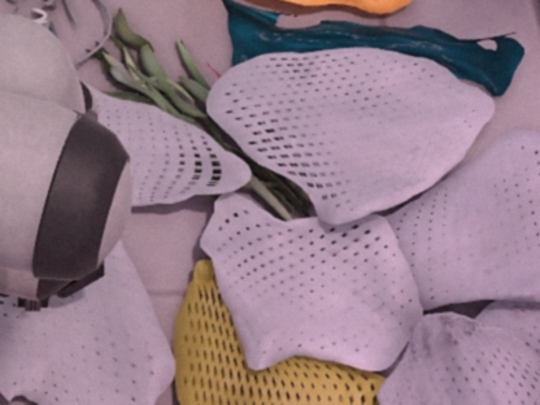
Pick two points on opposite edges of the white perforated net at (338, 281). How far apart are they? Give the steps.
Actual span: about 19.0 cm
Opposite edges: (216, 280), (415, 282)
Span in the image = sqrt((415 - 216)^2 + (282 - 280)^2) = 199 px
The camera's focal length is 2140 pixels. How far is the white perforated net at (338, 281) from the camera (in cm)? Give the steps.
Depth = focal length * actual span / span in the image = 2140 * 19.0 / 199 = 204.3 cm
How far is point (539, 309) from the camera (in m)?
2.06
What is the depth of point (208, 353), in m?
1.98
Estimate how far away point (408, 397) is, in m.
1.96
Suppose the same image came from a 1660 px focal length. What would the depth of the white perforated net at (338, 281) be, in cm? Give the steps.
Depth = focal length * actual span / span in the image = 1660 * 19.0 / 199 = 158.5 cm
